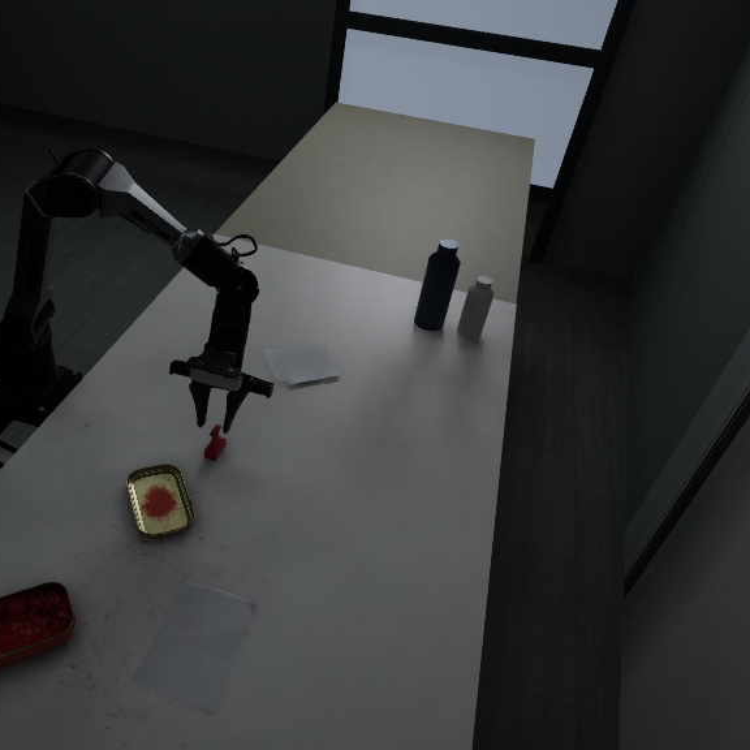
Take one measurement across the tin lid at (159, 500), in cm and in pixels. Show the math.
Physical size ≈ 8.7 cm
Edge pixels: (131, 507), (188, 493)
Size in the image = √((188 - 131)² + (507 - 493)²) = 59 px
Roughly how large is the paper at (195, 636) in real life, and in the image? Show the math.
Physical size ≈ 15.0 cm
Edge pixels: (172, 696), (215, 588)
Size in the image = √((215 - 172)² + (696 - 588)²) = 116 px
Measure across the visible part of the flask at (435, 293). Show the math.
Physical size ≈ 19.8 cm
Edge pixels: (427, 330), (449, 239)
Size in the image = √((449 - 427)² + (330 - 239)²) = 94 px
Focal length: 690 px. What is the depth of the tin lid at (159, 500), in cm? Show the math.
Distance = focal length × physical size / size in the image = 690 × 8.7 / 59 = 101.7 cm
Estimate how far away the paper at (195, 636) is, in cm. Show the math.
Distance = focal length × physical size / size in the image = 690 × 15.0 / 116 = 89.2 cm
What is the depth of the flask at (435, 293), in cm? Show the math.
Distance = focal length × physical size / size in the image = 690 × 19.8 / 94 = 145.3 cm
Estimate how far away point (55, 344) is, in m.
2.536
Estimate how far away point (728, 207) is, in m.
2.078
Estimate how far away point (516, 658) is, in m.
1.704
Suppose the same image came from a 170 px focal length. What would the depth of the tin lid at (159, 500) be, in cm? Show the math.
Distance = focal length × physical size / size in the image = 170 × 8.7 / 59 = 25.1 cm
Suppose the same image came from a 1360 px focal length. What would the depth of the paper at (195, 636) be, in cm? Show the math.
Distance = focal length × physical size / size in the image = 1360 × 15.0 / 116 = 175.9 cm
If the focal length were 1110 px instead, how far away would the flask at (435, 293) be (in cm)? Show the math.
Distance = focal length × physical size / size in the image = 1110 × 19.8 / 94 = 233.8 cm
